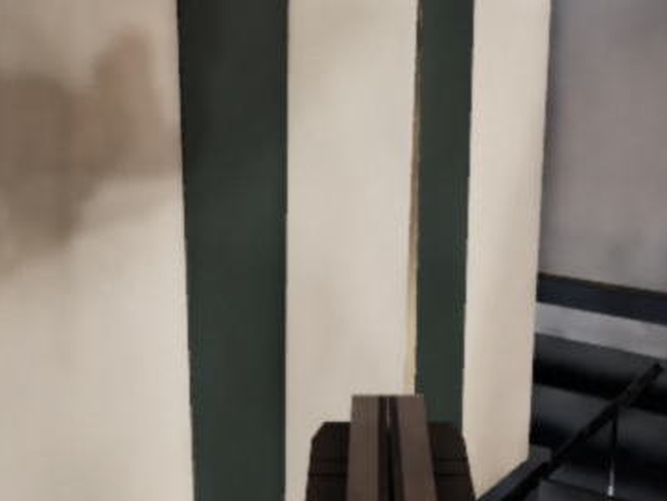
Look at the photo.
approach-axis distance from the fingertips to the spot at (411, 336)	18.4 centimeters
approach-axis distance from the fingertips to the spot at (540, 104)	29.7 centimeters
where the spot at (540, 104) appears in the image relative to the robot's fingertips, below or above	Above
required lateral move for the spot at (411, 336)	Right
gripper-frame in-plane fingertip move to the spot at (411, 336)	Right 1.5 centimeters and down 8.8 centimeters
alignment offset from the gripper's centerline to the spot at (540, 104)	Right 8.3 centimeters and down 2.2 centimeters
